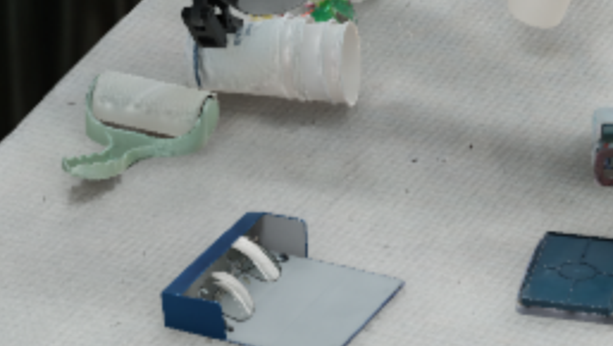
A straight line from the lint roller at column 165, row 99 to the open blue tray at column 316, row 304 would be 0.3 metres long.
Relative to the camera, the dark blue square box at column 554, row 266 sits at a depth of 3.9 metres.
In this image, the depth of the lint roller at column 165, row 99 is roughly 4.1 metres.
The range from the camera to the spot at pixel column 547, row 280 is 3.8 metres.
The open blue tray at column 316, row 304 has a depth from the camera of 3.8 metres.
